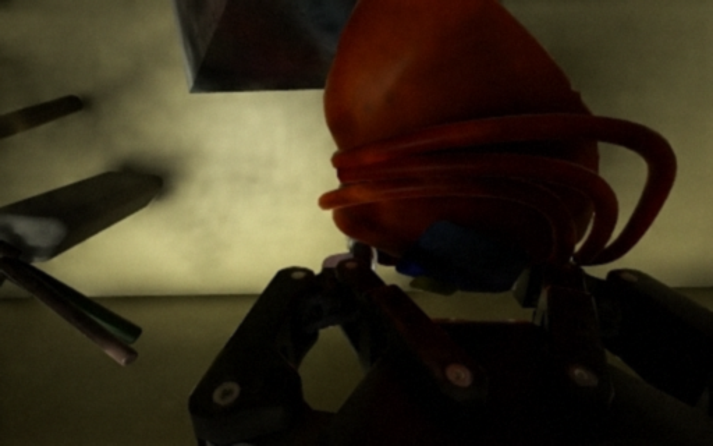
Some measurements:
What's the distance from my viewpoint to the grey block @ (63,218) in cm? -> 14.9
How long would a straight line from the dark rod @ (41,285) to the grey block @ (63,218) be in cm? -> 3.1
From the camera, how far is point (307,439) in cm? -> 7.2
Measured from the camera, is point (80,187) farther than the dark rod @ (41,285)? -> Yes
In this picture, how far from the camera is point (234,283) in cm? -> 25.3
